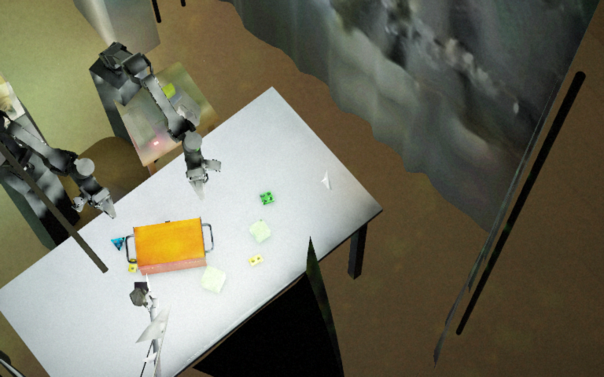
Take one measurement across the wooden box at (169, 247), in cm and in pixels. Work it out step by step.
Real span ≈ 16.5 cm
Opposite edges: (166, 221), (173, 270)
Span in the image = √((173 - 166)² + (270 - 221)²) = 49 px
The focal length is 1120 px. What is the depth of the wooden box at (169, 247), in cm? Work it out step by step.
Distance = focal length × real span / span in the image = 1120 × 16.5 / 49 = 377.1 cm
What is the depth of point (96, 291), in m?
3.668
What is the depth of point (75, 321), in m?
3.631
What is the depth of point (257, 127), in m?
3.884
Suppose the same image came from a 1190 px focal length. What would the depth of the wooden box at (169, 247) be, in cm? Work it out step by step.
Distance = focal length × real span / span in the image = 1190 × 16.5 / 49 = 400.7 cm
